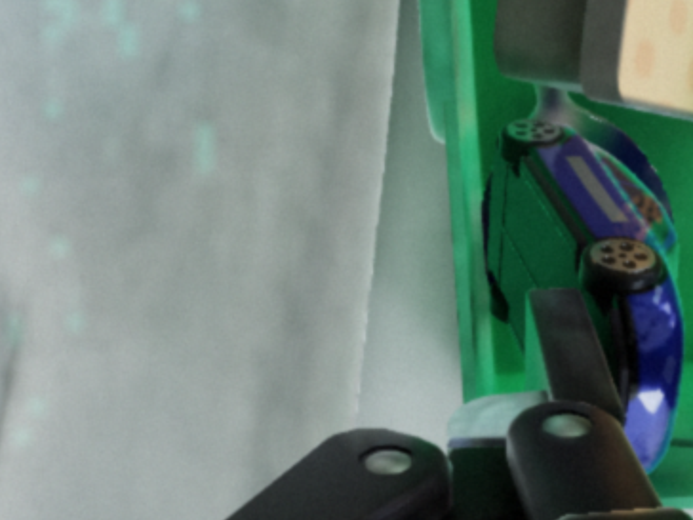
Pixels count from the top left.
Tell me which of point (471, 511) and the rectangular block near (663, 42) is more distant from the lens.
The rectangular block near (663, 42).
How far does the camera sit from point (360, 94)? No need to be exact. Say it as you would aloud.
Eight inches.
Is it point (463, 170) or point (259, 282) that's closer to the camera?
Point (463, 170).
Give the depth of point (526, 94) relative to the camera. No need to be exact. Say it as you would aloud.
Nine inches.
